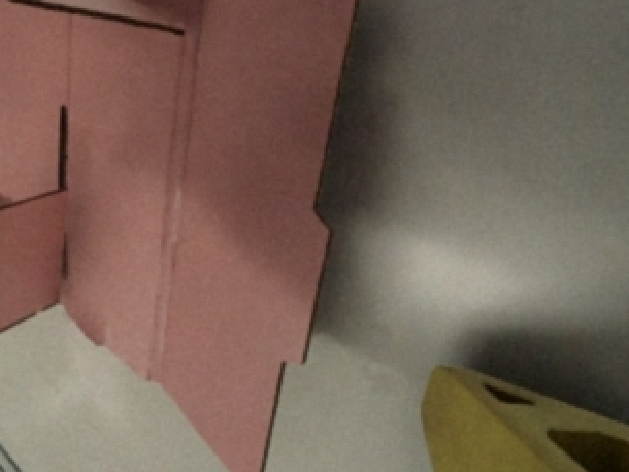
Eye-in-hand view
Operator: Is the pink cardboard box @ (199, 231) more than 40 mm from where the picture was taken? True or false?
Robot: true
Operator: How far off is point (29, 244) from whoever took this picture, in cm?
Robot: 11.5 cm
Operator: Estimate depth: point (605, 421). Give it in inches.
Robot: 3.4 in
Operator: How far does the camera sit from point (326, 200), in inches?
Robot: 4.2 in
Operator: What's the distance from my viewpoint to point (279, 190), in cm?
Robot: 8.4 cm
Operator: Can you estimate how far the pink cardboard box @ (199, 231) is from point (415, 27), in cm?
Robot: 5.7 cm
